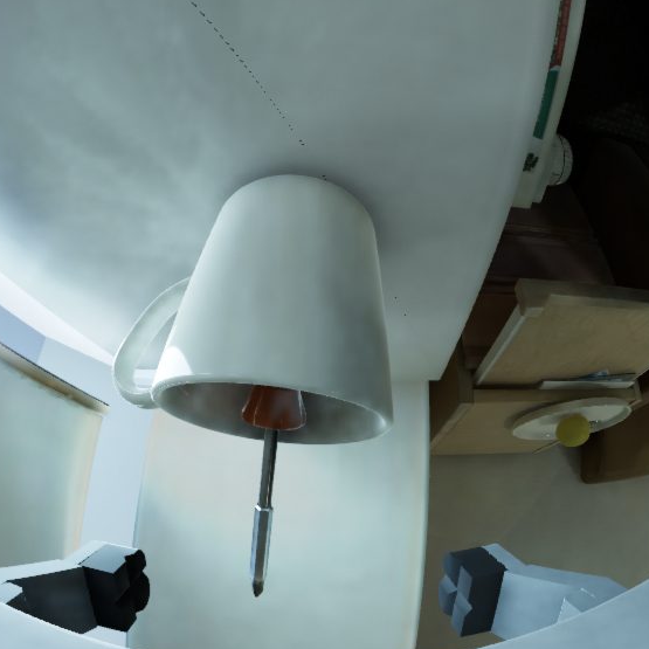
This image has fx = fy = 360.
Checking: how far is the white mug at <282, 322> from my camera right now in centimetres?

10.2 centimetres.

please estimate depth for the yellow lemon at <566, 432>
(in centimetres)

55.1 centimetres.

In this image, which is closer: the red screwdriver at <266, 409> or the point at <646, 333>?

The red screwdriver at <266, 409>.

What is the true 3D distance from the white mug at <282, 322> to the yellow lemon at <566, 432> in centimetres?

68.3 centimetres.

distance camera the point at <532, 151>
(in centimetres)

27.8 centimetres.

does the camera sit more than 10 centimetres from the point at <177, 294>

Yes.

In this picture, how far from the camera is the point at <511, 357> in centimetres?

47.4 centimetres.

